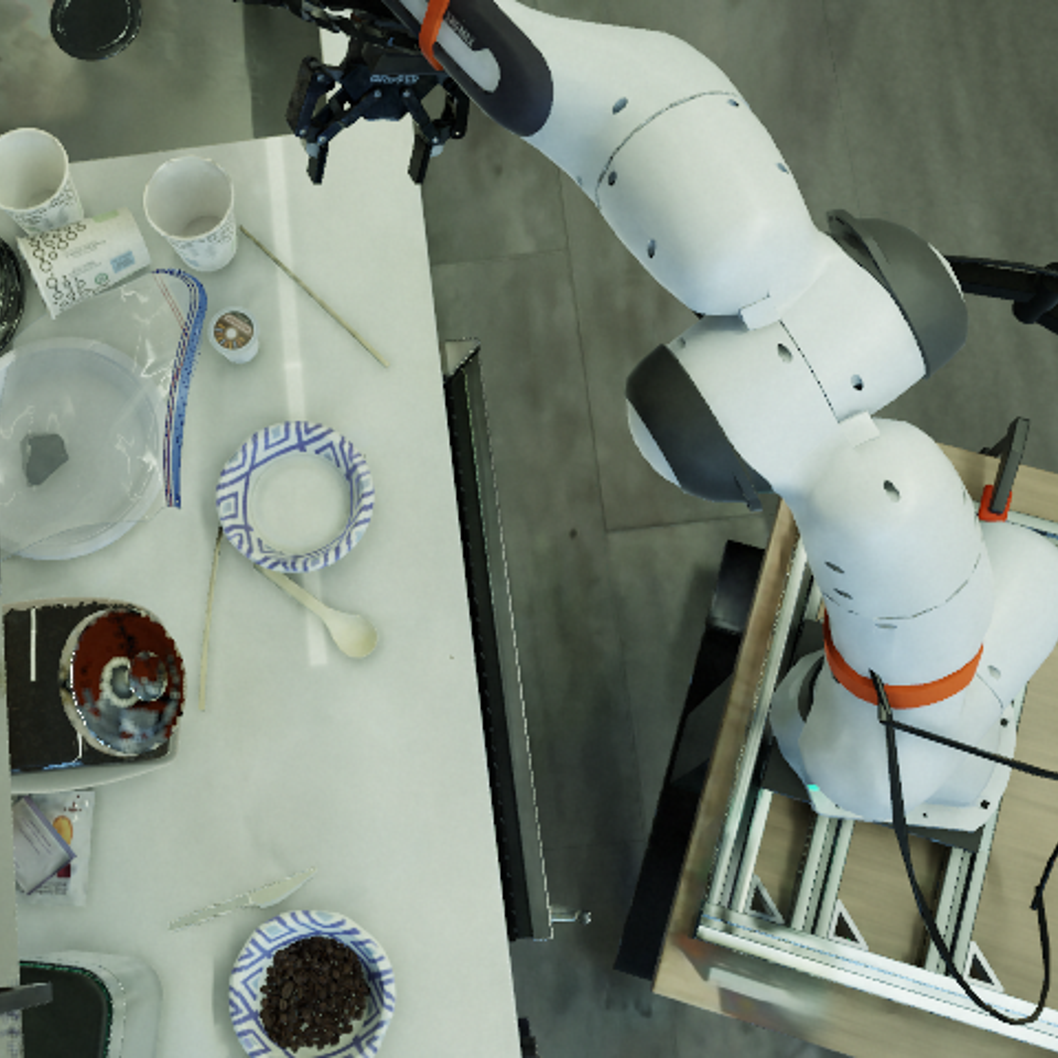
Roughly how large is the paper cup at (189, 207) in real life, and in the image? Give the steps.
True span ≈ 10.9 cm
Edges: (189, 157), (189, 263)
Apparent span = 263 - 157 = 106 px
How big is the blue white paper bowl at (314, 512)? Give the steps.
True span ≈ 15.0 cm
Edges: (240, 551), (350, 442)
Apparent span = sqrt((350 - 240)^2 + (551 - 442)^2) = 155 px
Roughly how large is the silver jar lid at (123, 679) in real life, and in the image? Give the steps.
True span ≈ 12.9 cm
Edges: (123, 608), (123, 756)
Apparent span = 756 - 608 = 148 px
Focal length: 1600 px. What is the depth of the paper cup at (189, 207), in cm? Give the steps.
Distance from the camera = focal length * true span / apparent span = 1600 * 10.9 / 106 = 164.5 cm
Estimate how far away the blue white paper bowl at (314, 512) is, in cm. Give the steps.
Distance from the camera = focal length * true span / apparent span = 1600 * 15.0 / 155 = 154.8 cm
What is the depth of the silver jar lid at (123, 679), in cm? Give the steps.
Distance from the camera = focal length * true span / apparent span = 1600 * 12.9 / 148 = 139.5 cm
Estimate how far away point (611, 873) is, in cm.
230.1
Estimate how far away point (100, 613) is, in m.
1.39
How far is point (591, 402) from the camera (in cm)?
245.9
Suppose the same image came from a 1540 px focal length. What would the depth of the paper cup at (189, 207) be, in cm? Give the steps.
Distance from the camera = focal length * true span / apparent span = 1540 * 10.9 / 106 = 158.4 cm
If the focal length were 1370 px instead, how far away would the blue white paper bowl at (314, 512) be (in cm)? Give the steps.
Distance from the camera = focal length * true span / apparent span = 1370 * 15.0 / 155 = 132.6 cm
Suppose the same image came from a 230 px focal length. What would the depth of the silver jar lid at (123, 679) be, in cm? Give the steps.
Distance from the camera = focal length * true span / apparent span = 230 * 12.9 / 148 = 20.0 cm
